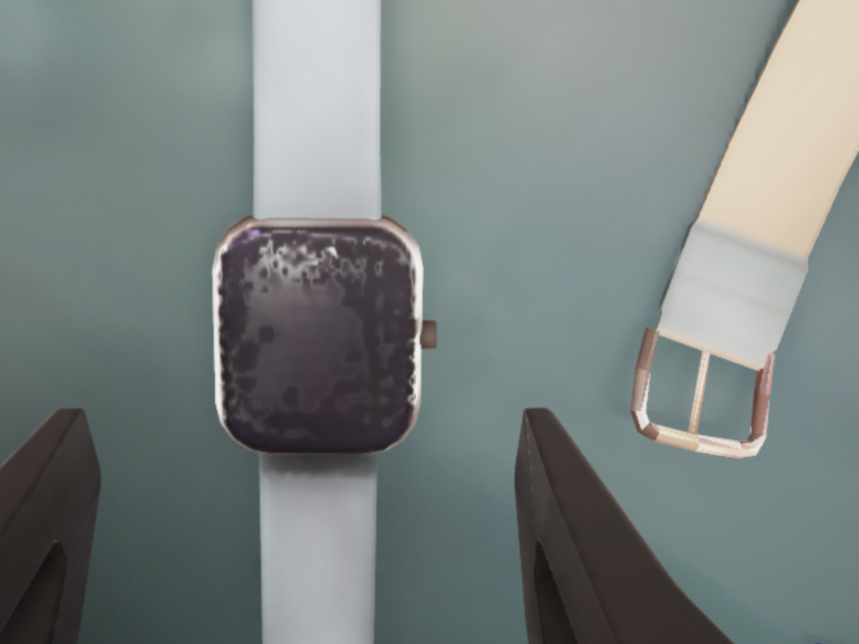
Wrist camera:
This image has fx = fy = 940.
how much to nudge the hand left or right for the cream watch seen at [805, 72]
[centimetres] 8.0cm to the right
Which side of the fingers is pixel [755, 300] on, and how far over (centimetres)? 7.4cm to the right
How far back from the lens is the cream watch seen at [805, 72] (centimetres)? about 15.5cm
